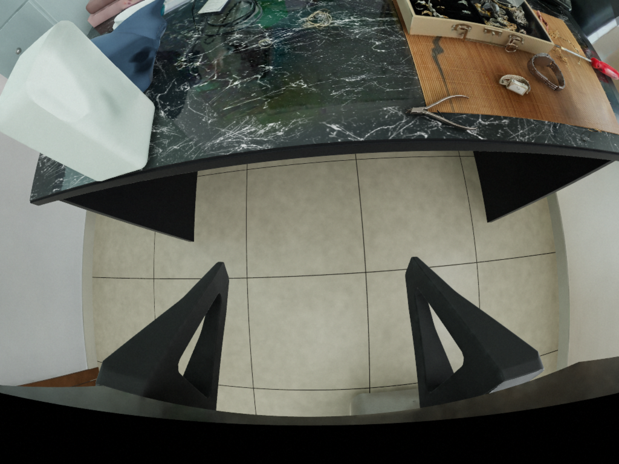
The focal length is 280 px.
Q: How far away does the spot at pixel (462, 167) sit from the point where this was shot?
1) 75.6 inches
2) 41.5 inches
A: 2) 41.5 inches
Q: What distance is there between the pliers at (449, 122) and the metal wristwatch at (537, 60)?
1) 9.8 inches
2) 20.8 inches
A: 1) 9.8 inches
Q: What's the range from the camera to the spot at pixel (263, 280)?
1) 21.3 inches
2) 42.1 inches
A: 2) 42.1 inches
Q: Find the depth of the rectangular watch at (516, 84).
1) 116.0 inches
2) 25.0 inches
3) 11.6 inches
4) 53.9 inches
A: 3) 11.6 inches
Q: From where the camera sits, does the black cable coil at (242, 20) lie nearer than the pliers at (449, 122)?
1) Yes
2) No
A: 2) No
